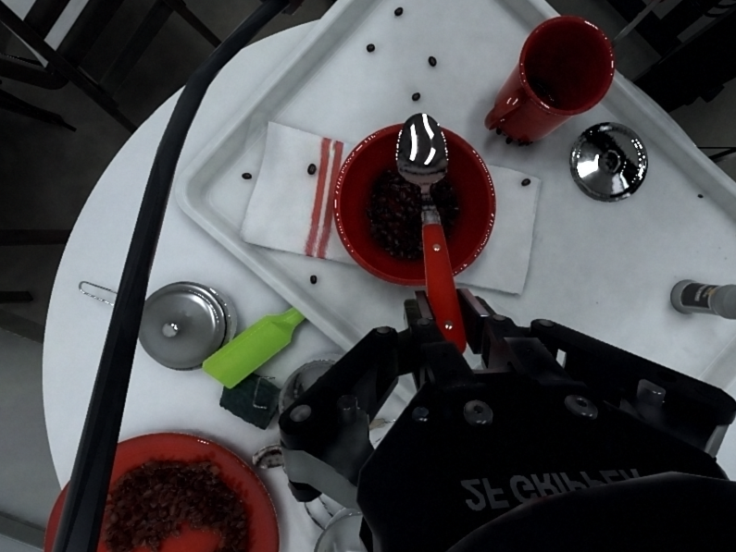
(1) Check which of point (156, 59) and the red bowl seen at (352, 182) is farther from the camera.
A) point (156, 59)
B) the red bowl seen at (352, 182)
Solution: A)
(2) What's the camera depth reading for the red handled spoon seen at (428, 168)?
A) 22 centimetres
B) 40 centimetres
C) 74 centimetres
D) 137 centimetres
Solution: A)
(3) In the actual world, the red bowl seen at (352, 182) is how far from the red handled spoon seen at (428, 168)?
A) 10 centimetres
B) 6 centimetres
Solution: A)
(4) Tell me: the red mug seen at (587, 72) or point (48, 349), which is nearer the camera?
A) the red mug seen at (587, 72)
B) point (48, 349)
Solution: A)
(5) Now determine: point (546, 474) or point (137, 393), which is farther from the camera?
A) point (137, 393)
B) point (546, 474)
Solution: A)
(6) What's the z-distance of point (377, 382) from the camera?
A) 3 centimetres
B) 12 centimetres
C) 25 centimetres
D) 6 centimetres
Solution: B)
